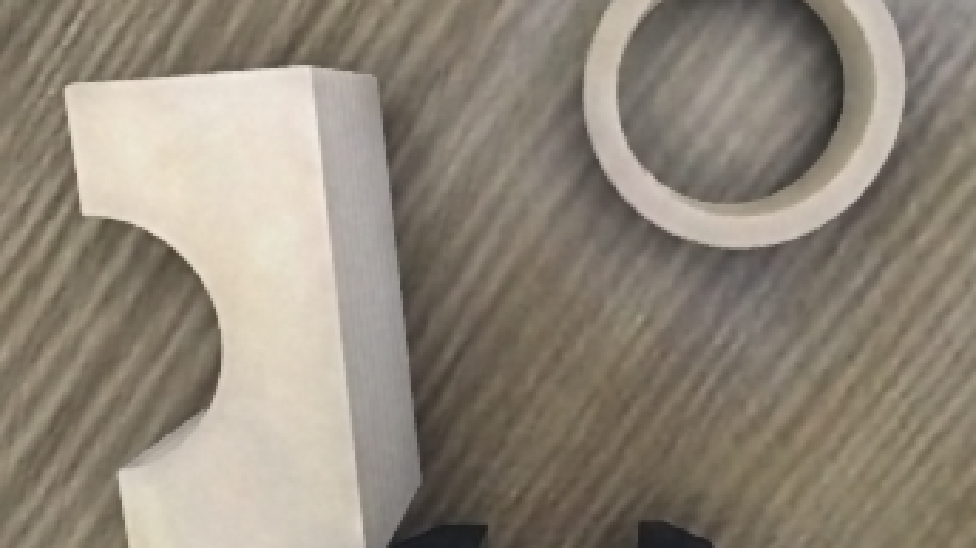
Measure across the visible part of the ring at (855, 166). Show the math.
True span ≈ 4.1 cm
Edges: (585, 86), (904, 86)
Span in pixels = 904 − 585 = 319 px
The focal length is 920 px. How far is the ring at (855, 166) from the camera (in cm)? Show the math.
Distance from the camera = focal length × true span ÷ span in pixels = 920 × 4.1 ÷ 319 = 11.8 cm
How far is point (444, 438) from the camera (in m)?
0.139
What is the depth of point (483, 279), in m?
0.137
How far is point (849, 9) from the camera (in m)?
0.118
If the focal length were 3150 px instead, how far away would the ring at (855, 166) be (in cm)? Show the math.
Distance from the camera = focal length × true span ÷ span in pixels = 3150 × 4.1 ÷ 319 = 40.5 cm
